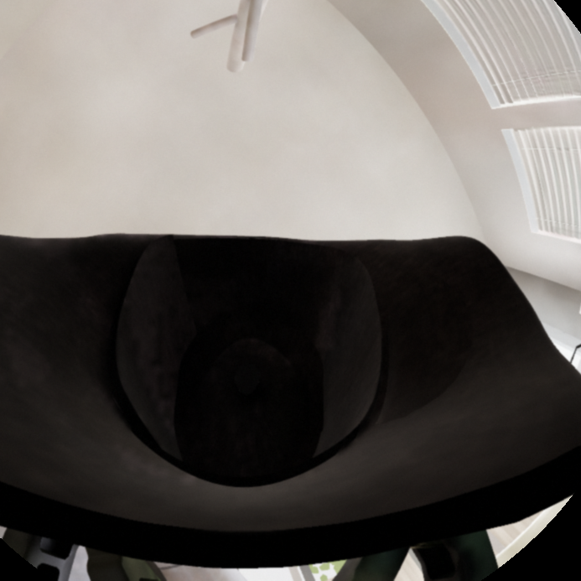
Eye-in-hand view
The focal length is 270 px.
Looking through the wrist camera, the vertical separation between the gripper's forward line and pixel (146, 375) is 1.0 cm up.
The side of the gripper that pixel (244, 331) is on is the left.
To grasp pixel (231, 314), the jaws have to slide left.
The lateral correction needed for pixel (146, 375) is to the left.
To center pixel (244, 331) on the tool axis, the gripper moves 1.4 cm left and 5.1 cm down.
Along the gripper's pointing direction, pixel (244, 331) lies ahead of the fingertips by 13.3 cm.
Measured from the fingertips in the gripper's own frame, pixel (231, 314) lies 2.7 cm left, 4.2 cm down and 14.8 cm forward.
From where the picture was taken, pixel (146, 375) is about 10.5 cm away.
